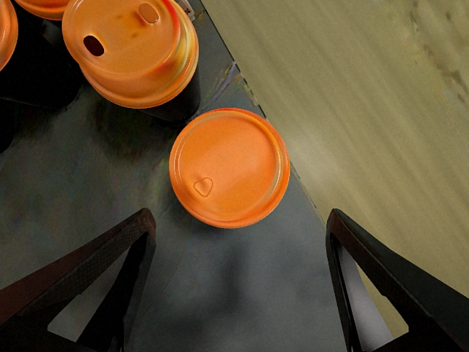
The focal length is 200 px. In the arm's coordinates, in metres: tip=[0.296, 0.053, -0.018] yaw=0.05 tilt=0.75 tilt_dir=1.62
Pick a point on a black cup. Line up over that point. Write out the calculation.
Black cup: at (46, 77)
Going straight down, the gripper lands at: (240, 214)
Offset right in the image ~ -0.183 m
Offset up in the image ~ 0.119 m
Image right, in the arm's axes = (cos(yaw), sin(yaw)) = (cos(0.05), sin(0.05)) = (0.999, 0.050)
Image up, in the arm's axes = (-sin(yaw), cos(yaw)) = (-0.050, 0.999)
Move = offset right * image right + offset up * image up = -0.183 * (0.999, 0.050) + 0.119 * (-0.050, 0.999) = (-0.189, 0.110) m
Target = tip + move = (0.296, 0.053) + (-0.189, 0.110) = (0.107, 0.163) m
Length of the move = sqrt((-0.189)**2 + 0.110**2) = 0.219 m
Already lined up (within 0.02 m)? 0.219 >= 0.02, so no
